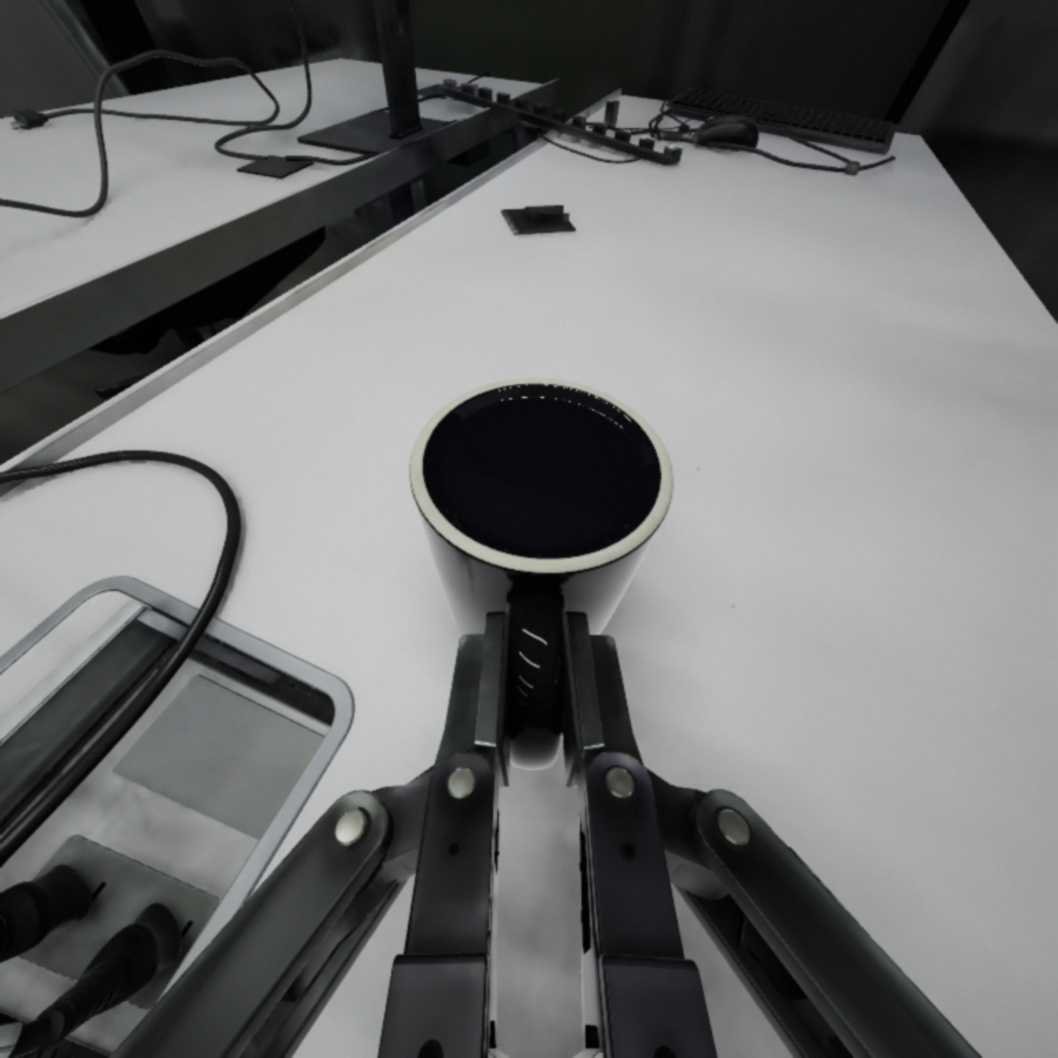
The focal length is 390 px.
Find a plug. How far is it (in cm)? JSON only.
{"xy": [128, 963], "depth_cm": 13.7}
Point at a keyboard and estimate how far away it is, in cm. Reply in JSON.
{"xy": [865, 134], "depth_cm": 75.7}
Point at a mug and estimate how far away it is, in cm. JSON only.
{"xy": [531, 518], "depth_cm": 11.1}
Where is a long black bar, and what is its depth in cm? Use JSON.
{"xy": [539, 109], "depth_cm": 71.7}
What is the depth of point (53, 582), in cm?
19.3
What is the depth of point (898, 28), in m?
0.98
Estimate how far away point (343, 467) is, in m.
0.24
